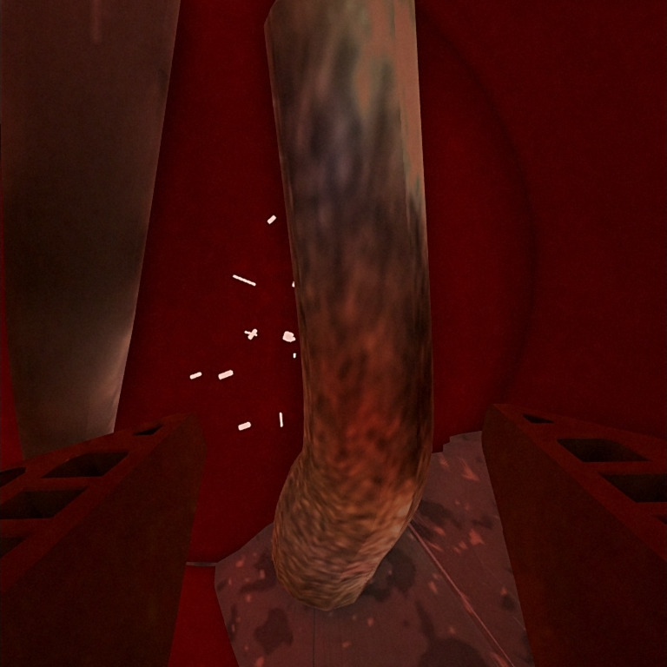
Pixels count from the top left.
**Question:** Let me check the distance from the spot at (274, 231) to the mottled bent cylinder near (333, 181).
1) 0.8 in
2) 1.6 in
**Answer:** 2)

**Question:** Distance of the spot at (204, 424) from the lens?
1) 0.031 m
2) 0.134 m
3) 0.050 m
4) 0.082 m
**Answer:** 2)

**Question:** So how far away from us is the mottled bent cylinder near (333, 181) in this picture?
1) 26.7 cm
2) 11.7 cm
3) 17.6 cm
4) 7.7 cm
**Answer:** 4)

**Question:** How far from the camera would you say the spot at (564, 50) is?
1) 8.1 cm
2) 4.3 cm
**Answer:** 1)

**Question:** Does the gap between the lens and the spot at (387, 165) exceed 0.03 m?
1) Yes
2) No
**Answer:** 1)

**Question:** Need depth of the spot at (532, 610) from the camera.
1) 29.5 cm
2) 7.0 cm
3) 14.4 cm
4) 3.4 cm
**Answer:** 2)

